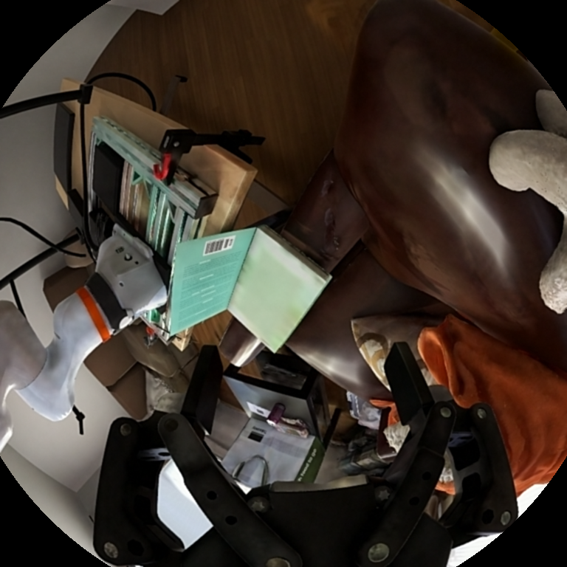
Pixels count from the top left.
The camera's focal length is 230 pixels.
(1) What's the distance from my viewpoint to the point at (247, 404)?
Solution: 136.3cm
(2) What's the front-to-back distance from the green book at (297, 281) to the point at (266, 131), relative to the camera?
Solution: 52.0cm
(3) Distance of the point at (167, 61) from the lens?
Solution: 83.9cm
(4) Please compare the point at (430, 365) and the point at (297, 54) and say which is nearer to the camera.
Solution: the point at (430, 365)
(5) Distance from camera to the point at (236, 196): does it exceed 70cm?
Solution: no
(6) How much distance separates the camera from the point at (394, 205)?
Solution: 21.9cm
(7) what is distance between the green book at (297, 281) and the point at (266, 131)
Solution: 89.2cm
